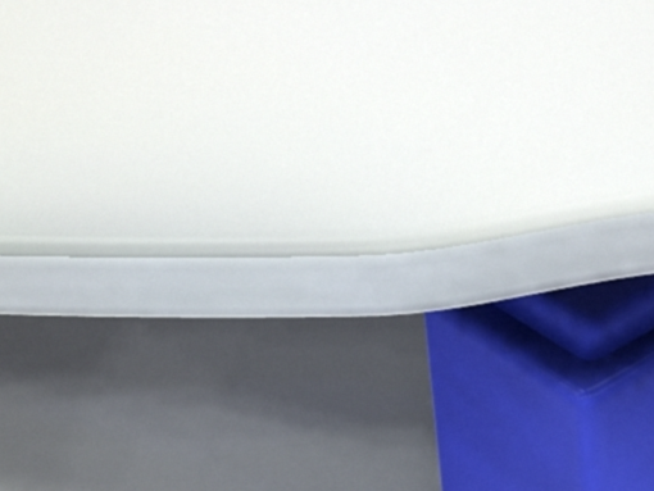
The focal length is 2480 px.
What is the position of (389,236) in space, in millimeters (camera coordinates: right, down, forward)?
(7, -1, 299)

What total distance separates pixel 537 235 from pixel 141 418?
12.8 cm

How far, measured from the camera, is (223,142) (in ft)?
1.054

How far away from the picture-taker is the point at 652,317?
1.125ft

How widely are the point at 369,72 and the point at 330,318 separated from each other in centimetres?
10.3

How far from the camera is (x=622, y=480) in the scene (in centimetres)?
34.4

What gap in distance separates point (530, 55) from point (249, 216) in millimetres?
50

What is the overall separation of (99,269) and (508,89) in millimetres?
60

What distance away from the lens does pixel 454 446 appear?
367 millimetres

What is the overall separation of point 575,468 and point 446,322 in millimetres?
29

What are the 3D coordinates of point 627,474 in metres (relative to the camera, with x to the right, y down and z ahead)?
(0.042, 0.032, 0.344)

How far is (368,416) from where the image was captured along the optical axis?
40.5cm

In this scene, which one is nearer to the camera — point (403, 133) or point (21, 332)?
point (403, 133)

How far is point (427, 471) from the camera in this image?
39.1cm

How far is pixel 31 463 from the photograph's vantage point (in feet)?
1.323

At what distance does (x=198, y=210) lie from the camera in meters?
0.308

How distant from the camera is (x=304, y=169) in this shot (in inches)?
12.35

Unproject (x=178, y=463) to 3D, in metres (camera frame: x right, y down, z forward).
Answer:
(-0.024, 0.035, 0.399)

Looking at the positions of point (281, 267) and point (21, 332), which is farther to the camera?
point (21, 332)

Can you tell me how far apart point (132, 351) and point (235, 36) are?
96 mm
